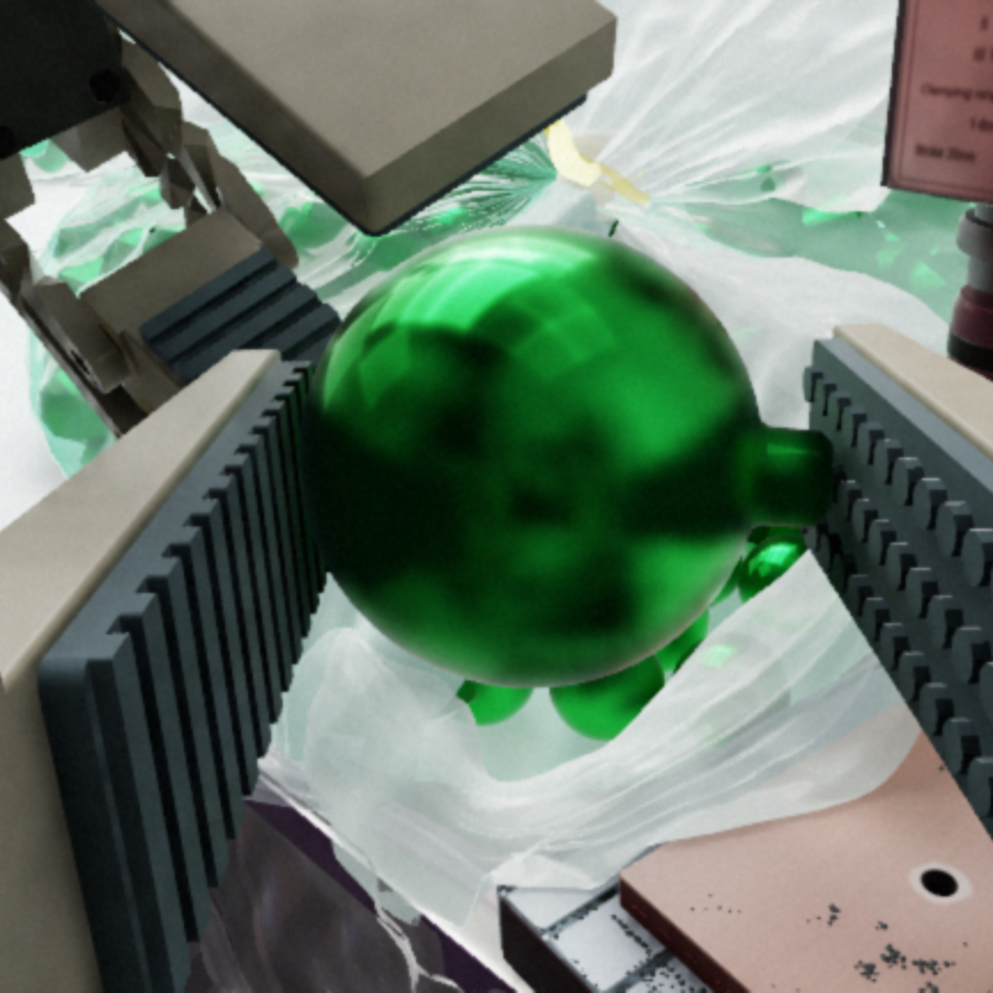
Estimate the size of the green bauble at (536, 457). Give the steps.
Physical size ≈ 3.5 cm
Opposite edges: (361, 615), (707, 304)
Size in the image = √((707 - 361)² + (615 - 304)²) = 465 px
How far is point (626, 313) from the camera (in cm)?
8.0
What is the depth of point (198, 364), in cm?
13.3
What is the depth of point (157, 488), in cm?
6.5
